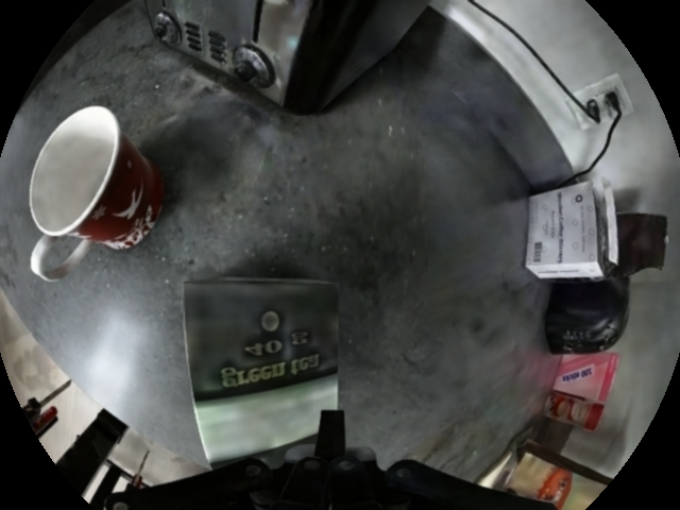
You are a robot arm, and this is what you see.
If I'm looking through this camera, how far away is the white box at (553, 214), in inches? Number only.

12.0

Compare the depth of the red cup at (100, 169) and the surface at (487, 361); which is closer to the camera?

red cup at (100, 169)

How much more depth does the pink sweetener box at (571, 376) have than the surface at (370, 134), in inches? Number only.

4.4

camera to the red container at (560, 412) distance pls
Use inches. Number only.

12.9

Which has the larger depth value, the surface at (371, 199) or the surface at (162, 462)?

surface at (162, 462)

